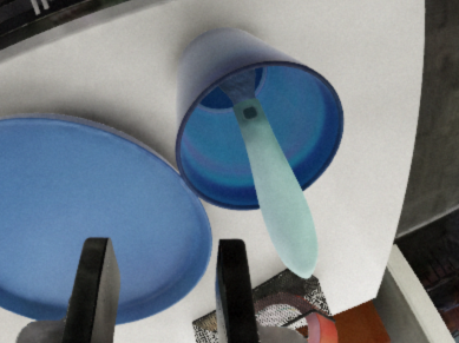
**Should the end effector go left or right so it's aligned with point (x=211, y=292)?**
Right

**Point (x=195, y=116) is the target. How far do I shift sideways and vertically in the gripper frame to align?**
1.1 centimeters right; 1.8 centimeters down

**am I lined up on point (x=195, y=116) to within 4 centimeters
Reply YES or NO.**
YES

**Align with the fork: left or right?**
Right

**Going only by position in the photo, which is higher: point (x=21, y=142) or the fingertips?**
Point (x=21, y=142)

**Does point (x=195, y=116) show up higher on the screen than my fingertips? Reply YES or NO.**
YES

